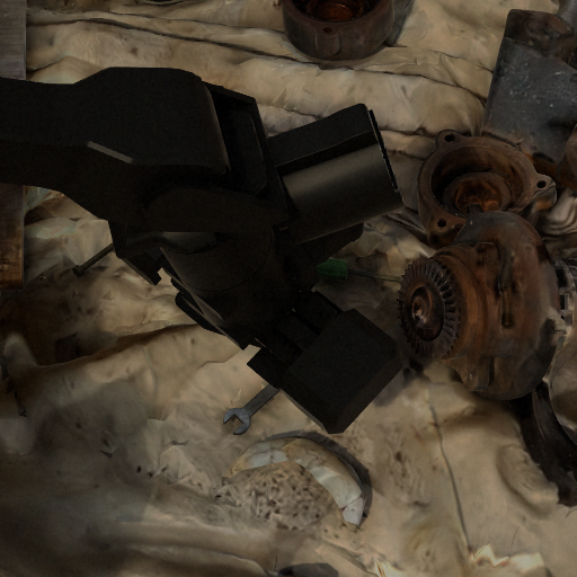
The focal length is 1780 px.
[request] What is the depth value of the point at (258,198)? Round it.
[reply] About 87 cm
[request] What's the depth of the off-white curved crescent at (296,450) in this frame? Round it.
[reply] About 107 cm
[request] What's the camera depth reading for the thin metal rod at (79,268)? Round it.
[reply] About 117 cm
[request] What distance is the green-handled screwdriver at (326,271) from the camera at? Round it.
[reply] About 117 cm
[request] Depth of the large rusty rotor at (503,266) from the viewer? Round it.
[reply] About 110 cm
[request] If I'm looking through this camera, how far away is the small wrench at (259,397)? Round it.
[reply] About 111 cm
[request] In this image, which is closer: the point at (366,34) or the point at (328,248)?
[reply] The point at (328,248)
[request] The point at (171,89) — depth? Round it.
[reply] About 86 cm
